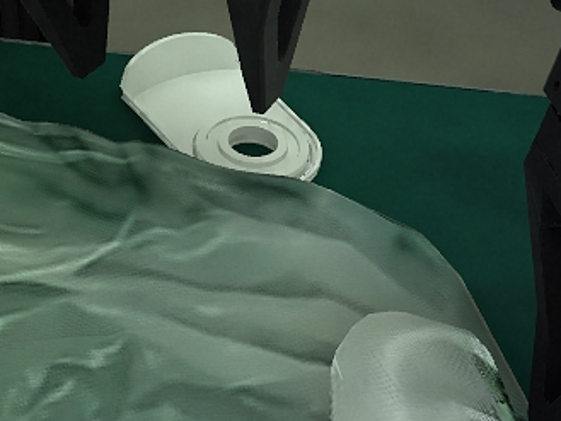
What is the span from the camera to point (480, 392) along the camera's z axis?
22.3 centimetres

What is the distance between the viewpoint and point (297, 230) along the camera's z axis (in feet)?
0.905

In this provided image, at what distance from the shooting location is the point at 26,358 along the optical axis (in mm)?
243

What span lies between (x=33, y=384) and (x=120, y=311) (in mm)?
33

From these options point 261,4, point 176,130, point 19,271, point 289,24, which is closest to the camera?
point 261,4

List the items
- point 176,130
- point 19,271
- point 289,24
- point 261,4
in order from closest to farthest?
point 261,4 < point 289,24 < point 19,271 < point 176,130

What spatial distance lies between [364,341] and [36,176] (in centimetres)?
12.8

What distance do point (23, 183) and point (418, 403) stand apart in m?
0.148

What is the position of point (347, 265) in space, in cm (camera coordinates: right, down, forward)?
(2.1, 1.7, 26.9)

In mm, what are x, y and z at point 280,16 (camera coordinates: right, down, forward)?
(0, -54, 234)

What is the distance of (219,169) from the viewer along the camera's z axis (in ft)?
0.965

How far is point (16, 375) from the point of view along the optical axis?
0.239 metres

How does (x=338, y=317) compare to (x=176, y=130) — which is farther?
(x=176, y=130)

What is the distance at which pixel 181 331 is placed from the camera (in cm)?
25.2

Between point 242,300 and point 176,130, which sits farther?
point 176,130

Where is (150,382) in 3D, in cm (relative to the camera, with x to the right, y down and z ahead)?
(-3.7, 4.9, 24.2)

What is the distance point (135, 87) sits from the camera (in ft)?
1.138

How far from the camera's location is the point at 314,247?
272mm

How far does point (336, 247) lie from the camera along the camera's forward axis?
0.272m

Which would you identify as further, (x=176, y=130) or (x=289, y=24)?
(x=176, y=130)

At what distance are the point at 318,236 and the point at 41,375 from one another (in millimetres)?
95

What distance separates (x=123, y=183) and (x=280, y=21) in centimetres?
8.5

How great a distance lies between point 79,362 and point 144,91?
5.57 inches
